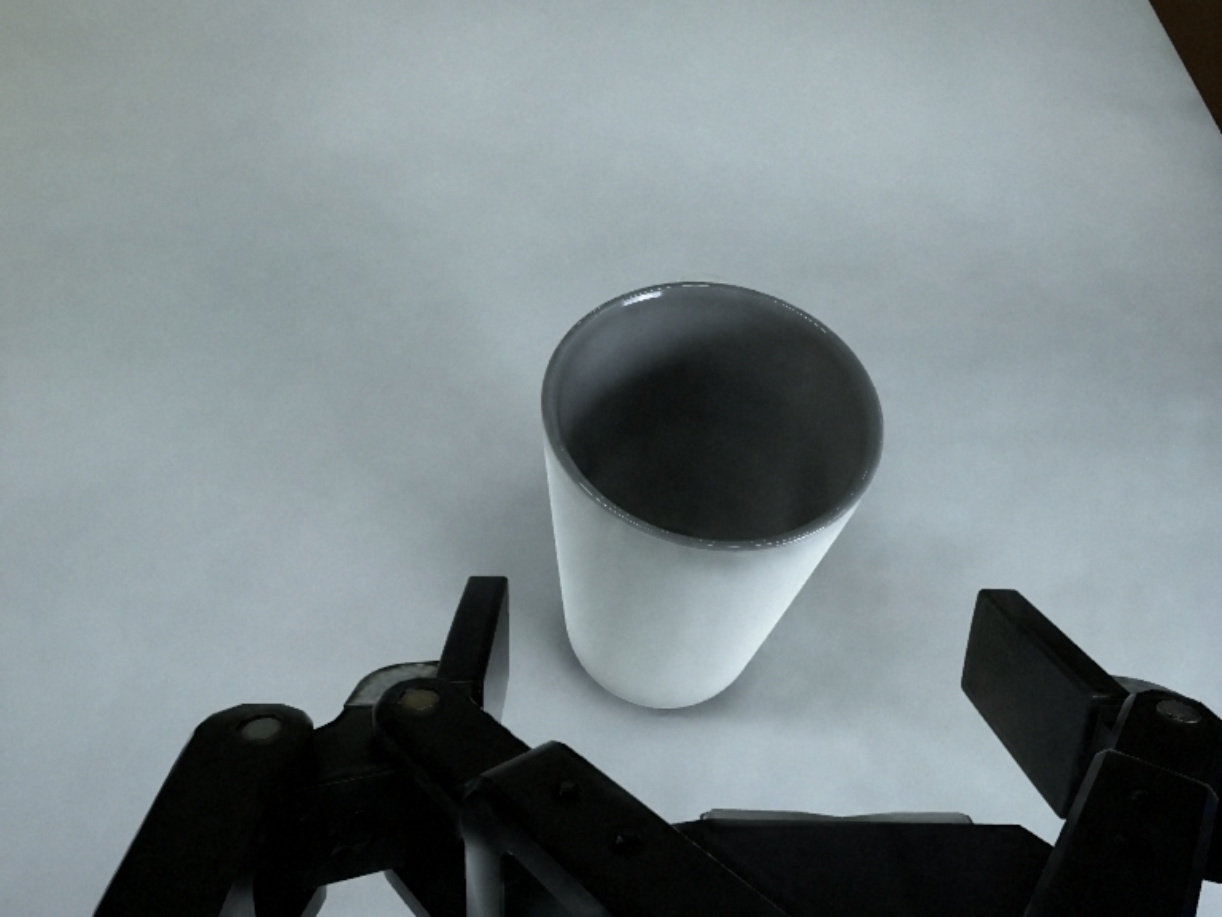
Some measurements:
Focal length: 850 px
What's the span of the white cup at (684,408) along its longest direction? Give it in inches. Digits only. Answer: 4.8
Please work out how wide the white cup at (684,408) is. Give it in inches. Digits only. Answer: 3.1
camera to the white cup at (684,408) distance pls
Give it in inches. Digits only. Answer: 10.5
